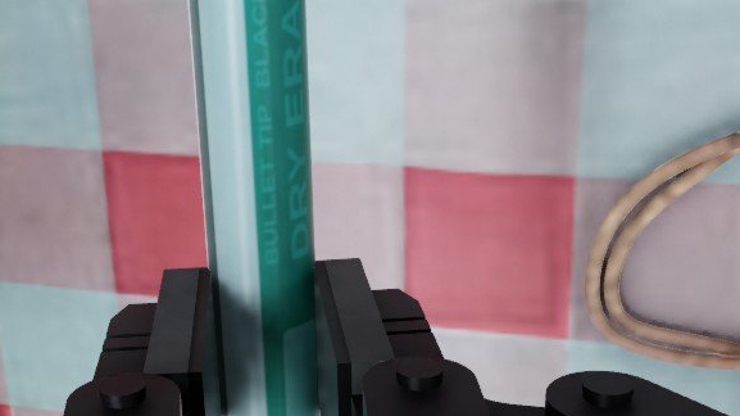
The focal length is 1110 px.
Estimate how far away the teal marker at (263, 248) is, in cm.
15.4
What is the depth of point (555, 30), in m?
0.24
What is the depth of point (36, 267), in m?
0.31
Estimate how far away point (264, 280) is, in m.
0.15
